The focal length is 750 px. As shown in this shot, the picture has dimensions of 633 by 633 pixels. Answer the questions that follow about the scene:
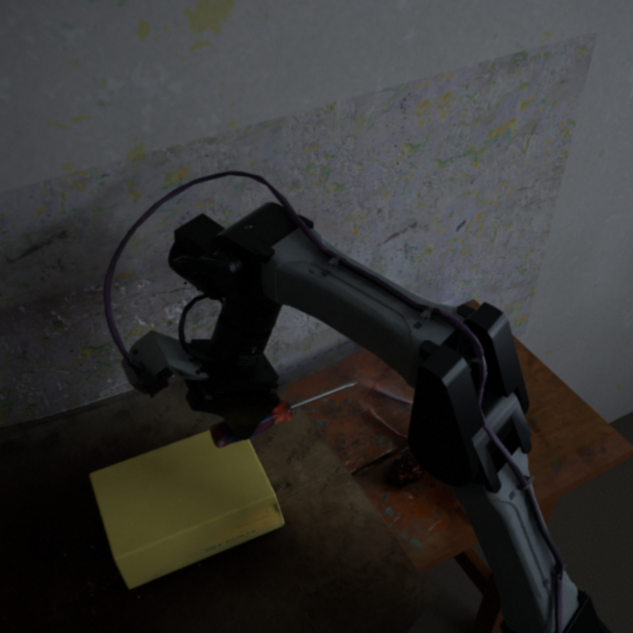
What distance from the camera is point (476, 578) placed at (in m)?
1.495

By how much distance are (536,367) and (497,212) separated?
254 mm

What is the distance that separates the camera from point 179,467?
35.83 inches

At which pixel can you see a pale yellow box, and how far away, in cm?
[216,497], 88.0 cm

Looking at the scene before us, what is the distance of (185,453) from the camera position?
924mm

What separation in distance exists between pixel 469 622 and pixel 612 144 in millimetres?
1023

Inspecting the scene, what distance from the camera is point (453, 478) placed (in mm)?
611

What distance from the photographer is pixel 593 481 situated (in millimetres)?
1847

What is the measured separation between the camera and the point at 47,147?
77.5cm

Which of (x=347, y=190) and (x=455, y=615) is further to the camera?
(x=455, y=615)

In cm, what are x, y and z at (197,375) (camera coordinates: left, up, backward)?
(12.0, -5.9, -75.0)

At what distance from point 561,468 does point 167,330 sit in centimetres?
56.3

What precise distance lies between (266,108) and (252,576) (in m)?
0.552

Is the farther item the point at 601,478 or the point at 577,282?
the point at 601,478

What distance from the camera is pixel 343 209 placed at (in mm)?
1027

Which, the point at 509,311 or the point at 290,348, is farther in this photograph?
the point at 509,311

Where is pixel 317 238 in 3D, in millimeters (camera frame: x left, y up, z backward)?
(-1, 68, -652)

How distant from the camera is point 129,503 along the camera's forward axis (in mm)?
875
